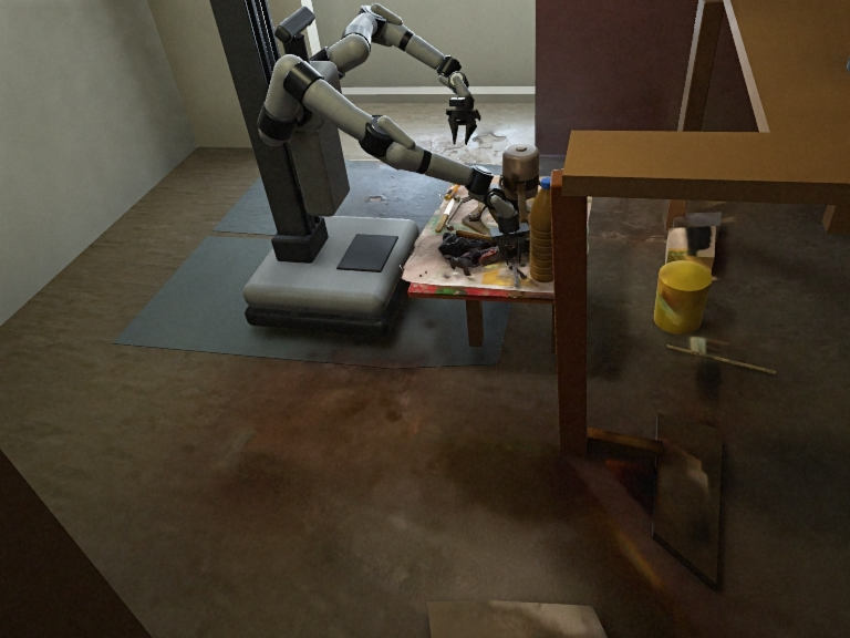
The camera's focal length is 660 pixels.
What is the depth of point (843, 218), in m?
2.252
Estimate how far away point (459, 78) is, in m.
2.067
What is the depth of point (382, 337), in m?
2.031
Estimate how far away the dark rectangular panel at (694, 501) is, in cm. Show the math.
Real span ≈ 14.6 cm
Edge pixels: (653, 500), (719, 503)
Apparent span = sqrt((719 - 653)^2 + (503 - 500)^2) = 66 px
Depth = focal length * real span / apparent span = 660 * 14.6 / 66 = 146.0 cm
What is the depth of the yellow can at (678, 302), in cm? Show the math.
Real span ≈ 22.0 cm
Edge pixels: (671, 333), (689, 261)
Apparent span = sqrt((689 - 671)^2 + (333 - 261)^2) = 74 px
Depth = focal length * real span / apparent span = 660 * 22.0 / 74 = 196.2 cm
